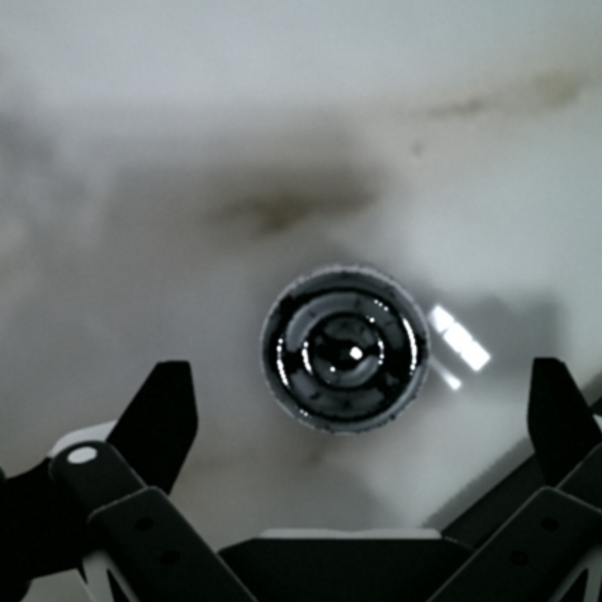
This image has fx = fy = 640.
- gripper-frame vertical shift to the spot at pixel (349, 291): Up 0.016 meters.
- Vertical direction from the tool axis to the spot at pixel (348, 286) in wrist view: Up.
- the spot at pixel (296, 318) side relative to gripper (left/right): Left.
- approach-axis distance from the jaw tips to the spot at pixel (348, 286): 0.017 meters.
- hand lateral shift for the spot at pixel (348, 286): Left 0.005 meters.
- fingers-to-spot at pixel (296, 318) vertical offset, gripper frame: Up 0.008 meters.
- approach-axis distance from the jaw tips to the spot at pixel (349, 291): 0.017 meters.
